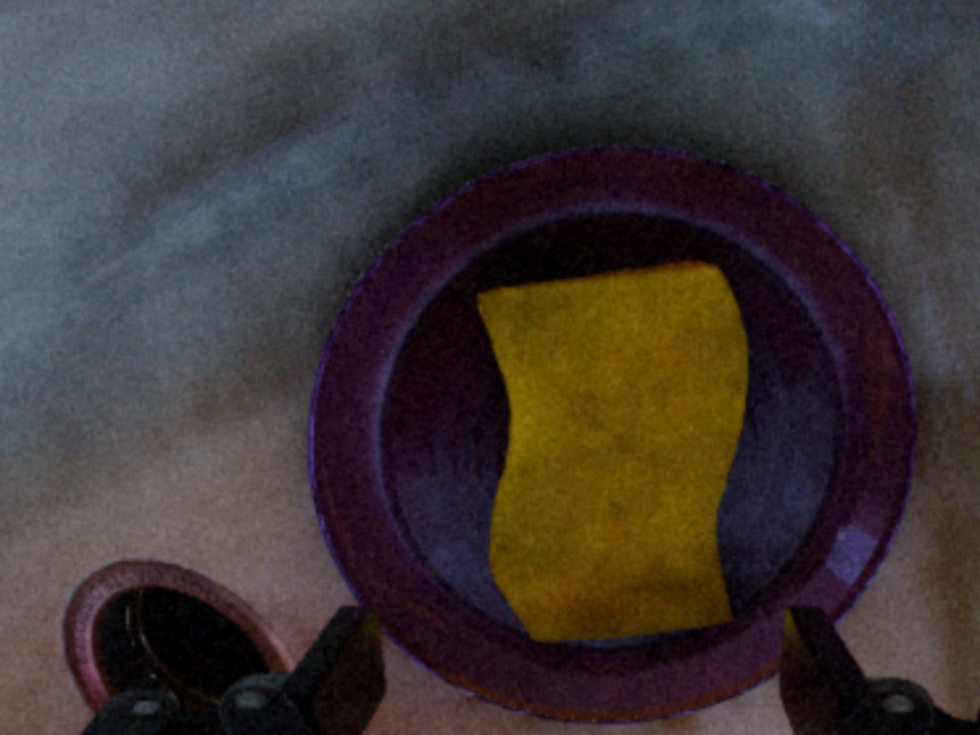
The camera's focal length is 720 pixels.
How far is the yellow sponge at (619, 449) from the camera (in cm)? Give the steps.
True size ~ 6.7 cm
Edge pixels: (506, 455), (737, 444)
Size in pixels = sqrt((737 - 506)**2 + (455 - 444)**2) = 231 px
Distance from the camera = focal length * true size / size in pixels = 720 * 6.7 / 231 = 20.9 cm
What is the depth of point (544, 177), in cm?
18.8
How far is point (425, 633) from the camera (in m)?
0.231
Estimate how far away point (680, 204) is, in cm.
20.1
